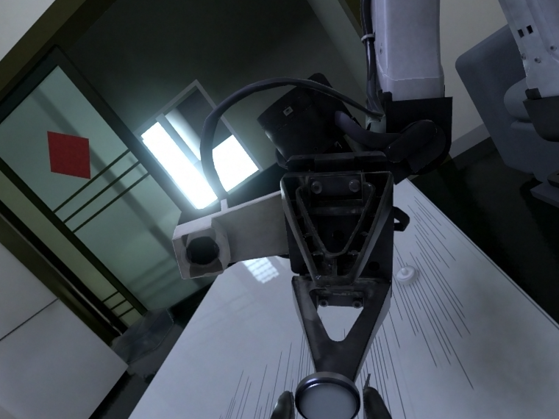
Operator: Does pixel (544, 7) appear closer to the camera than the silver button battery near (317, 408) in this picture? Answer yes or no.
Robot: No.
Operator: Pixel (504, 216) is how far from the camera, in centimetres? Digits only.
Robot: 99.4
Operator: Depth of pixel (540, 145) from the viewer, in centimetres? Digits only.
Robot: 80.1
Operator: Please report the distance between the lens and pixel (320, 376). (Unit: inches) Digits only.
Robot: 3.3
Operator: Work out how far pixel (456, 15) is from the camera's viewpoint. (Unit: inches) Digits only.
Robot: 54.2
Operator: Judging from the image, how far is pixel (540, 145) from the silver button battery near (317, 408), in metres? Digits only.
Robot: 1.139
